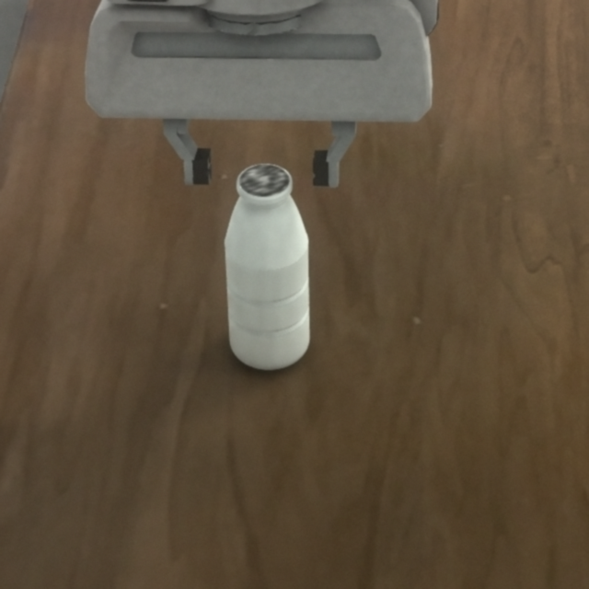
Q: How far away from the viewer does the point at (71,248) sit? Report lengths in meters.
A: 1.53 m
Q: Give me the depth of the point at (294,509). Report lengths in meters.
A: 1.35 m
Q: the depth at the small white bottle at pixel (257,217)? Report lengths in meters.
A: 1.36 m
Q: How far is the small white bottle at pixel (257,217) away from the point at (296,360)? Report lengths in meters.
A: 0.12 m
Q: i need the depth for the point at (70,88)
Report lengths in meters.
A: 1.66 m
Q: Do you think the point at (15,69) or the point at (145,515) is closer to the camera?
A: the point at (145,515)
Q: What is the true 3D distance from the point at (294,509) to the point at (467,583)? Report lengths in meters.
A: 0.11 m
